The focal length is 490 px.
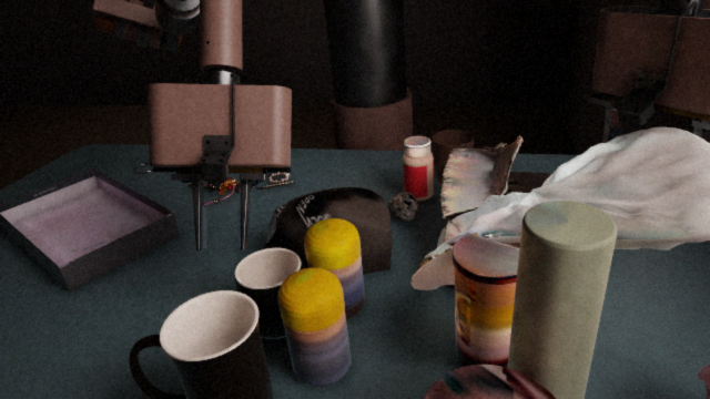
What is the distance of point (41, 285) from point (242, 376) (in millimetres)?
433

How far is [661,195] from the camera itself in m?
0.374

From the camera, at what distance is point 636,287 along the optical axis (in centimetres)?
55.8

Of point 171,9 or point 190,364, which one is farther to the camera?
point 171,9

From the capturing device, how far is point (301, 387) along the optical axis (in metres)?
0.478

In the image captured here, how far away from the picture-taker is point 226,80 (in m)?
0.503

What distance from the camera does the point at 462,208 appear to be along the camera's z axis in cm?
57.8

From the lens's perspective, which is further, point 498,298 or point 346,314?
point 346,314

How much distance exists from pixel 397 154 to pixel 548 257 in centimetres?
65.6

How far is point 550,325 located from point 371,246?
0.305m

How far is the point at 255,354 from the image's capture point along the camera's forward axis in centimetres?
40.6

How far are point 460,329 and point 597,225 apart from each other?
0.199 metres

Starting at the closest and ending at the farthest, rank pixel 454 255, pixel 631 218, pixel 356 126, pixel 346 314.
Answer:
1. pixel 631 218
2. pixel 454 255
3. pixel 346 314
4. pixel 356 126

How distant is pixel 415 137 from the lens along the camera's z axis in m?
0.756

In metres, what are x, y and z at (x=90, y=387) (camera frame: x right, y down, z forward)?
(-0.273, 0.194, 0.502)

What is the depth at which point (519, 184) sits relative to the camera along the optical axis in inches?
25.70

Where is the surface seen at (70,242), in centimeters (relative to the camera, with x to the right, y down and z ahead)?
(-44.2, 6.6, 75.5)
